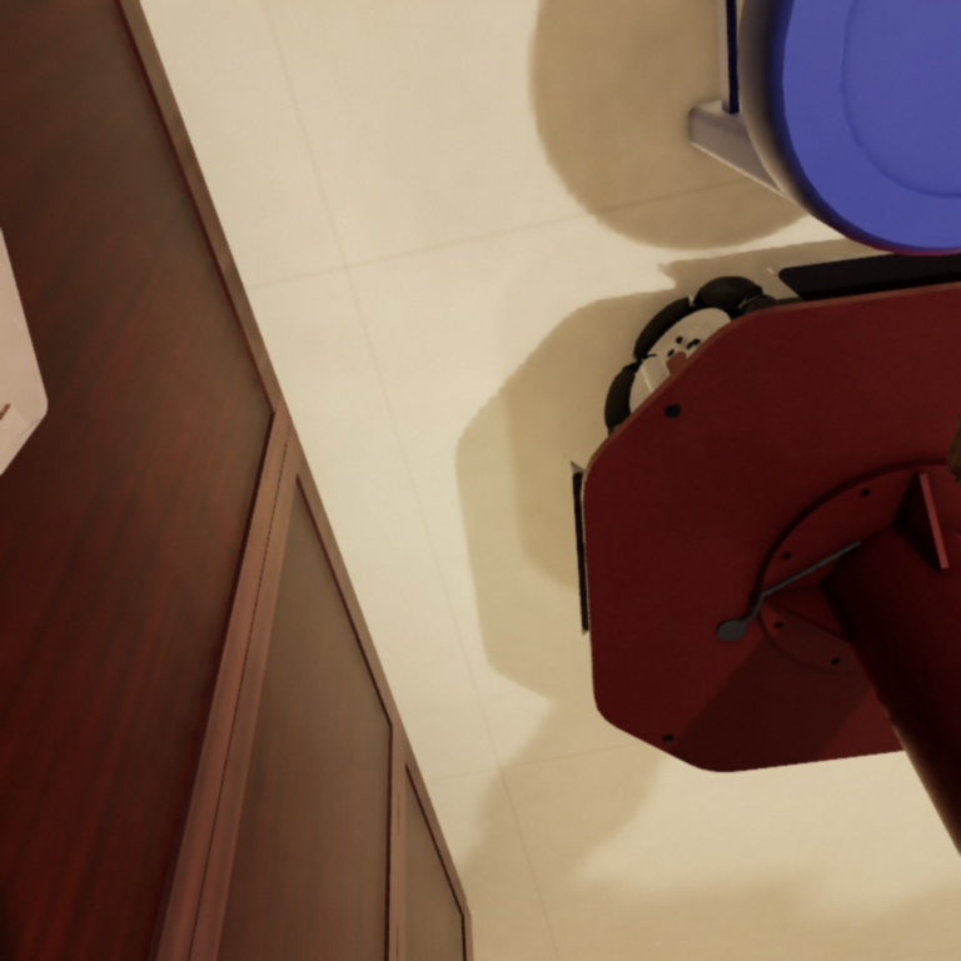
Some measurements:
Prompt: How far laterally do the gripper fingers have to travel to be aligned with pixel (36, 507)?
Response: left: 23.3 cm

Prompt: Give me the fingertip distance to pixel (29, 842).
Response: 42.3 cm

Prompt: How far must the end effector move forward until its tips are level with pixel (36, 507)?
Response: 28.3 cm

